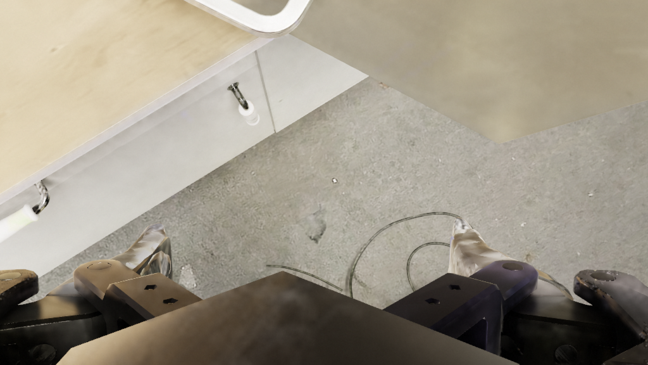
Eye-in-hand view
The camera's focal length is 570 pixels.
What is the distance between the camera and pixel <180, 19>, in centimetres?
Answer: roughly 46.3 cm
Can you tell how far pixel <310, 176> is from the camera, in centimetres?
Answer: roughly 135.7 cm
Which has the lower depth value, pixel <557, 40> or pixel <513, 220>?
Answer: pixel <557, 40>
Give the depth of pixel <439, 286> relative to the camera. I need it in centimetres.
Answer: roughly 11.3 cm
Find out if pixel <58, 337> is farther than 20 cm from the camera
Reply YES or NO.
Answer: NO
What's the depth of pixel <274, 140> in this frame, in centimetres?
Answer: roughly 135.5 cm
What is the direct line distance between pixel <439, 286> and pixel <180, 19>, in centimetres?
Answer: roughly 40.6 cm
